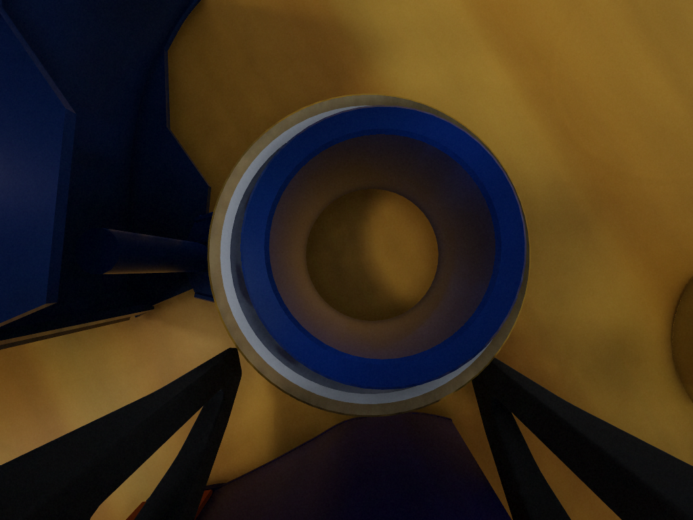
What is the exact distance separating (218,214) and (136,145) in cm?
8.7

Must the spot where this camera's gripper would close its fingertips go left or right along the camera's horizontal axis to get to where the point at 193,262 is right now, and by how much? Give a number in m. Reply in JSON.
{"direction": "left", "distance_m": 0.064}

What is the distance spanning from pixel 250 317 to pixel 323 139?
0.05m

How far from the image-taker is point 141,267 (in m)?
0.09

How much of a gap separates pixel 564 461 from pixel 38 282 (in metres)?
0.12

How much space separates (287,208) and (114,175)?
91mm

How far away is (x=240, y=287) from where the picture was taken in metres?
0.08

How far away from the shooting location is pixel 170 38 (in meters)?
0.13

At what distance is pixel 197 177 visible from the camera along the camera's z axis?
0.13 meters

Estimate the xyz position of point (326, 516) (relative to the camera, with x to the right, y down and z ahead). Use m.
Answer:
(-0.005, 0.070, 0.077)

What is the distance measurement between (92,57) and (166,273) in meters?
0.09

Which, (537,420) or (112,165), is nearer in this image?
(537,420)

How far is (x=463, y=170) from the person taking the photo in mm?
74

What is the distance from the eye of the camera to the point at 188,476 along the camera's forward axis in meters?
0.08

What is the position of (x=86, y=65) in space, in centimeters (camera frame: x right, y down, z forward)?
(-9.5, -7.1, 10.4)

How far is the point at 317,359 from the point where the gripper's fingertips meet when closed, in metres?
0.04

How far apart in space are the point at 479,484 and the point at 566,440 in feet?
0.12

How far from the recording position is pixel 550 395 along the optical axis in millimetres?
73

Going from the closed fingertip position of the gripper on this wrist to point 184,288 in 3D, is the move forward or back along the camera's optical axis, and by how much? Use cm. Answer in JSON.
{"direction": "forward", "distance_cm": 1.8}

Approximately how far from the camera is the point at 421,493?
0.08 metres

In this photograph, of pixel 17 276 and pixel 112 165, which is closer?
pixel 17 276

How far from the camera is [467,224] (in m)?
0.09

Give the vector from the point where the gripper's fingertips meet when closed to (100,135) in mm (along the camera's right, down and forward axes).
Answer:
(-101, -89, 5)

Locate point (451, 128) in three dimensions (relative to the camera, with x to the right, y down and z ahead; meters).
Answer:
(0.027, -0.033, 0.072)

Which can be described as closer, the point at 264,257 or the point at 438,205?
the point at 264,257
